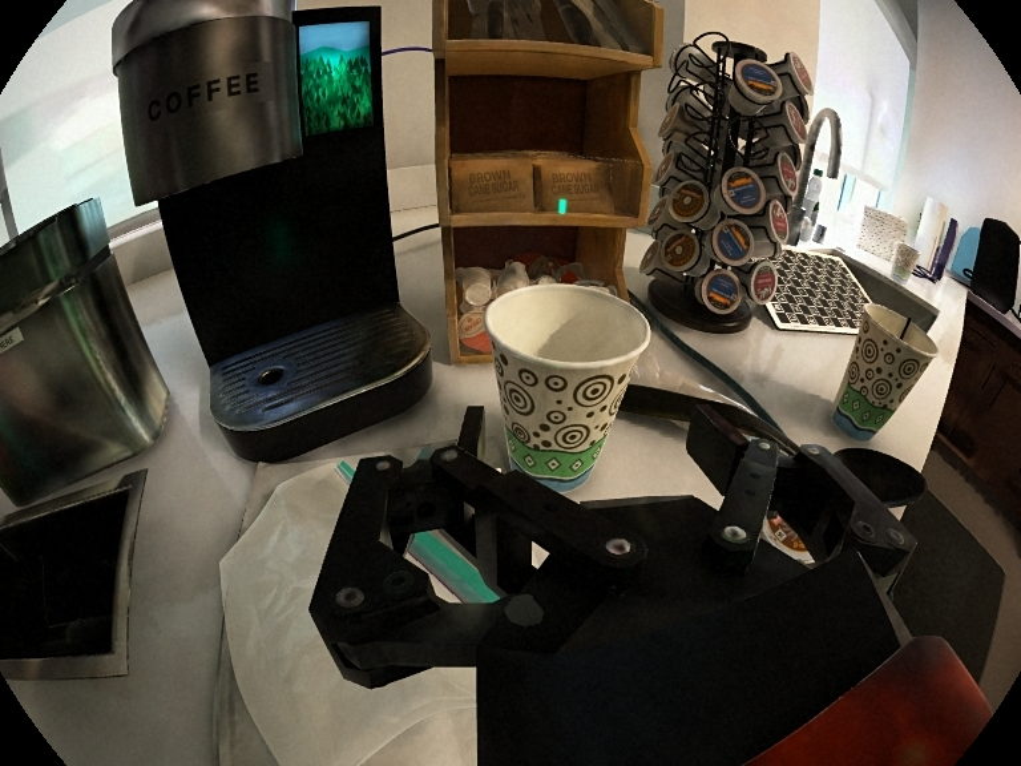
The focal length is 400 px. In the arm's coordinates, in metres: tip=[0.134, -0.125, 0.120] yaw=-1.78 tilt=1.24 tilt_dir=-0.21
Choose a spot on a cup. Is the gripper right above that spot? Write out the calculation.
Cup: at (557, 391)
Going straight down, the gripper lands at: (560, 537)
Offset right in the image ≈ -0.010 m
Offset up in the image ≈ 0.021 m
Image right, in the arm's axes = (cos(yaw), sin(yaw)) = (cos(-1.78), sin(-1.78)) = (-0.208, -0.978)
Image up, in the arm's axes = (-sin(yaw), cos(yaw)) = (0.978, -0.208)
Move = offset right × image right + offset up × image up = -0.010 × (-0.208, -0.978) + 0.021 × (0.978, -0.208) = (0.023, 0.005) m
Target = tip + move = (0.134, -0.125) + (0.023, 0.005) = (0.157, -0.120) m
Distance to move = √(0.023² + 0.005²) = 0.024 m
Lined up (within 0.02 m)? 0.024 ≥ 0.02, so no
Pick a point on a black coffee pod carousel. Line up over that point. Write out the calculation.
Black coffee pod carousel: at (727, 162)
Going straight down, the gripper lands at: (560, 537)
Offset right in the image ≈ 0.216 m
Offset up in the image ≈ 0.318 m
Image right, in the arm's axes = (cos(yaw), sin(yaw)) = (cos(-1.78), sin(-1.78)) = (-0.208, -0.978)
Image up, in the arm's axes = (-sin(yaw), cos(yaw)) = (0.978, -0.208)
Move = offset right × image right + offset up × image up = 0.216 × (-0.208, -0.978) + 0.318 × (0.978, -0.208) = (0.266, -0.277) m
Target = tip + move = (0.134, -0.125) + (0.266, -0.277) = (0.400, -0.402) m
Distance to move = √(0.266² + (-0.277)²) = 0.384 m
Lined up to begin with (within 0.02 m)? 0.384 ≥ 0.02, so no
